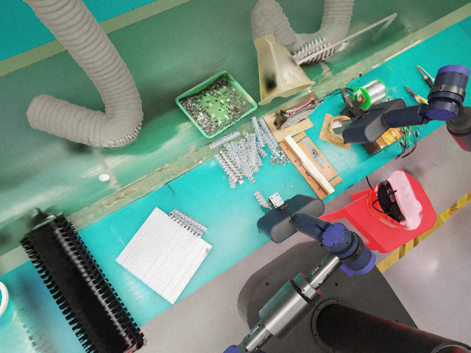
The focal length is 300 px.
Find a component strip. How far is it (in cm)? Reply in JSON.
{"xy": [304, 140], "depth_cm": 97.2}
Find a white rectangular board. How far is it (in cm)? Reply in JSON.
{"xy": [168, 249], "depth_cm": 83.3}
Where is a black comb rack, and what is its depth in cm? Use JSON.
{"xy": [82, 281], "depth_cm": 75.7}
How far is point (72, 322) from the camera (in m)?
0.728
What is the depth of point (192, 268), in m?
0.828
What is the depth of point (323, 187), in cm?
91.7
